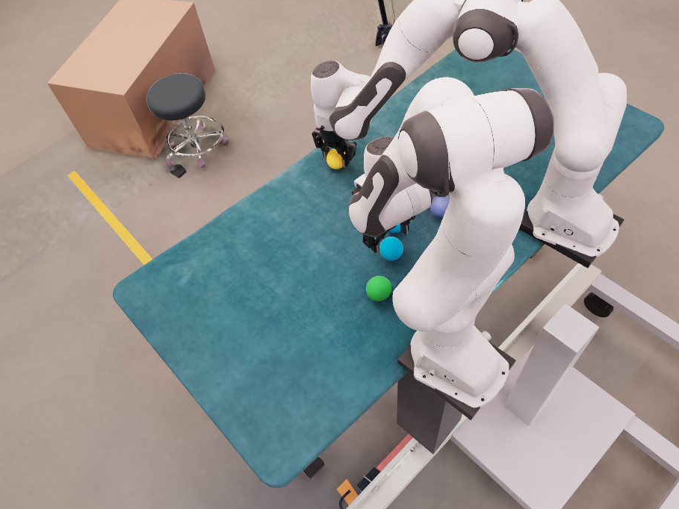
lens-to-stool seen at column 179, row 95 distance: 2.4 meters
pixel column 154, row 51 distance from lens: 2.6 meters
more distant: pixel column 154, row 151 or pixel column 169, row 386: pixel column 154, row 151
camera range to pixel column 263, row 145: 2.8 meters
